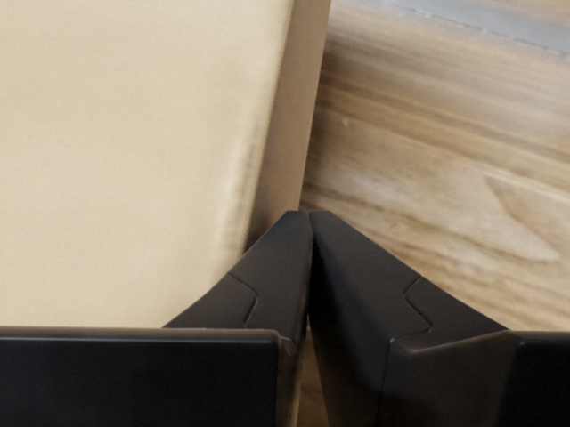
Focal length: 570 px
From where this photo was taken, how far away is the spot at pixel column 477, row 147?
8.8 inches
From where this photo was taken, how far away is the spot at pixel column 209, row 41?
4.4 inches
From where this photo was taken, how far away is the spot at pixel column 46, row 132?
4.1 inches
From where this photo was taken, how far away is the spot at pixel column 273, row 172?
4.3 inches
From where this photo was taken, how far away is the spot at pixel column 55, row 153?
4.0 inches
